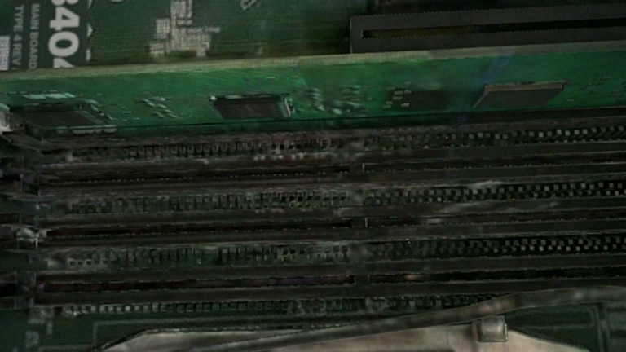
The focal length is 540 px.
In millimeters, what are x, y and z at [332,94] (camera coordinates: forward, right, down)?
(92, 3, -14)

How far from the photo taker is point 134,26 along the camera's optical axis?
0.12 metres

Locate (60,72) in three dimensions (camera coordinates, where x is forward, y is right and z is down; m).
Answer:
(0.079, -0.037, -0.015)

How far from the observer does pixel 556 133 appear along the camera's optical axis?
107 millimetres

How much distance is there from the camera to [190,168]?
0.10 metres

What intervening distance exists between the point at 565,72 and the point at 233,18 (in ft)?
0.22

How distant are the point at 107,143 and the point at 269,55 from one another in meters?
0.04

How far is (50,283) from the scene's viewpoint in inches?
3.99

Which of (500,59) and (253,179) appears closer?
(500,59)

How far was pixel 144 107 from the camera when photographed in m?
0.10

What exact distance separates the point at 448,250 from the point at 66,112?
0.243ft

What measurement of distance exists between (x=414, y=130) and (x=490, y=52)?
1.26 inches

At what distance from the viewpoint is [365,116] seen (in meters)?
0.10

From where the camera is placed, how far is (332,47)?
11.5 centimetres

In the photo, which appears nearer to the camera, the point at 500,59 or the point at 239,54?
the point at 500,59

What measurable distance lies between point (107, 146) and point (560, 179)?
91 mm

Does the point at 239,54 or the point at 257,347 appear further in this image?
the point at 239,54

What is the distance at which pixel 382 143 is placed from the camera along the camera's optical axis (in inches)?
4.30

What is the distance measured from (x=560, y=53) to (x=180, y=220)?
0.231 ft

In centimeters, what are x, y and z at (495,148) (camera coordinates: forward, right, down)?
(10.2, 3.5, -0.5)

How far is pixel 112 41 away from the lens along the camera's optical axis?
11.7 cm
